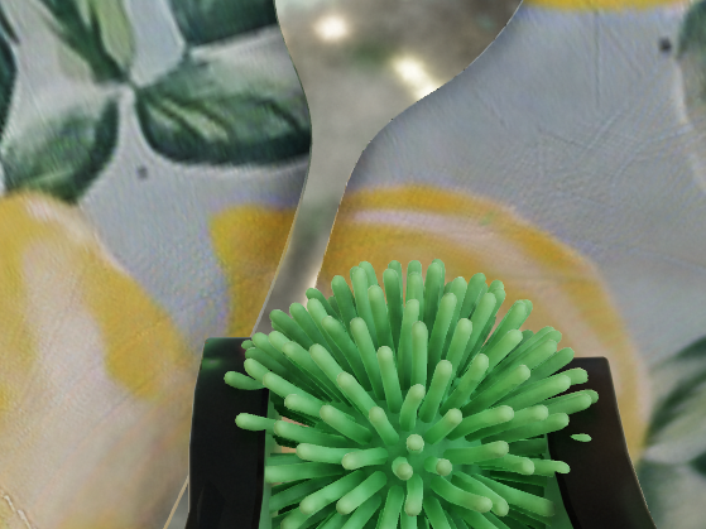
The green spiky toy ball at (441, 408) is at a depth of 5.4 inches.
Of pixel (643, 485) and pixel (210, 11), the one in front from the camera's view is pixel (210, 11).
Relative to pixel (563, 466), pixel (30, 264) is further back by 4.6 inches.
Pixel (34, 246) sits 9.8 inches from the camera.
